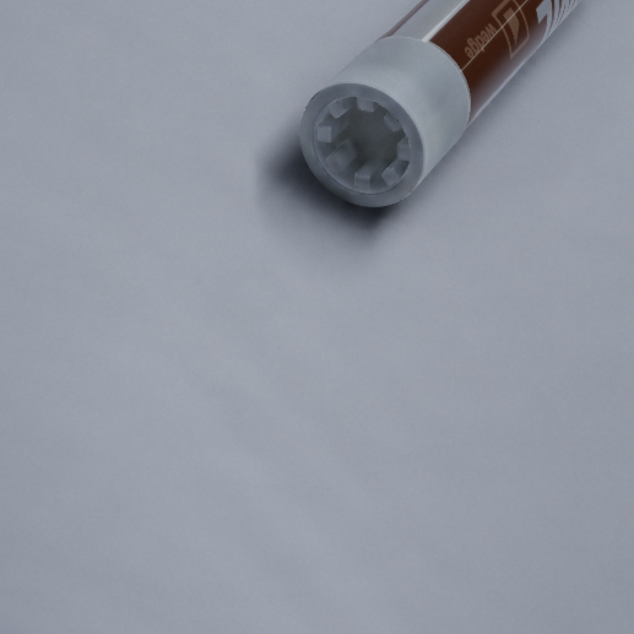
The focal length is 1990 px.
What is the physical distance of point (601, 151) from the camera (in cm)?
30.2

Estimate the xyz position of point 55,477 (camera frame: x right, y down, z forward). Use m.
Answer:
(-0.028, 0.017, 0.214)

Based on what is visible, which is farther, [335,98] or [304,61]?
[304,61]

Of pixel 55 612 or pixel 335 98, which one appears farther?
pixel 335 98

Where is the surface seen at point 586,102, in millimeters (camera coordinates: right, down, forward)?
(42, -33, 311)

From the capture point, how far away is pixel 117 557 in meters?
0.209

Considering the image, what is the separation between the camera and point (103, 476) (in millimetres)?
216

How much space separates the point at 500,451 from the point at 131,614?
0.060 metres

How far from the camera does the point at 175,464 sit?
0.728 feet

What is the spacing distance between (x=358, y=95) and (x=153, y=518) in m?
0.071

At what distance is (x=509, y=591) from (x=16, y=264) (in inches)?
2.73

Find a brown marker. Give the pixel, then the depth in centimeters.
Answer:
(407,97), 25.9 centimeters

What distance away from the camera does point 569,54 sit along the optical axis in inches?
12.59

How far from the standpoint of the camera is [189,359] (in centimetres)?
23.5

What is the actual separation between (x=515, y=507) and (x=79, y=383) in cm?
5.5

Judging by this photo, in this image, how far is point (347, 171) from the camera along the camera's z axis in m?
0.269

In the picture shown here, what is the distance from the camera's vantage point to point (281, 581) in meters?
0.215
